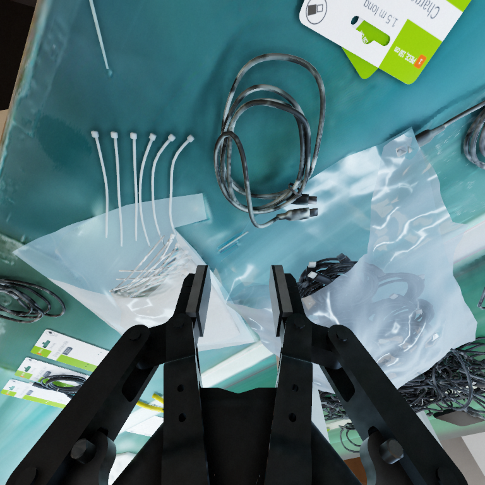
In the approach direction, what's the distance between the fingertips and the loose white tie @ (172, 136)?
4.4 inches
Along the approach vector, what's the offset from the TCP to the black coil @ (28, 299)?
3.8 inches
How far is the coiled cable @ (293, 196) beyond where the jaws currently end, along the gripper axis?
3.7 inches
